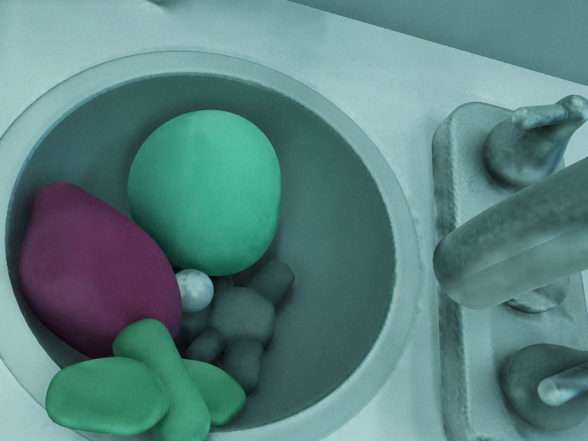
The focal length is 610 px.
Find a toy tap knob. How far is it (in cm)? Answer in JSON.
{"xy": [519, 145], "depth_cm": 24.0}
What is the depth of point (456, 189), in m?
0.247
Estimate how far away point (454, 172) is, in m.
0.250
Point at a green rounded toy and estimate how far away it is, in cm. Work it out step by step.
Location: (214, 193)
Opposite edges: (204, 110), (204, 272)
Size in the image = 272 - 110 = 162 px
True size ≈ 6.4 cm
Depth = focal length * true size / size in the image = 610 * 6.4 / 162 = 24.1 cm
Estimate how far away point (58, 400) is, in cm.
15.6
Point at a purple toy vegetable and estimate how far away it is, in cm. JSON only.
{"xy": [111, 304], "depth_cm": 19.2}
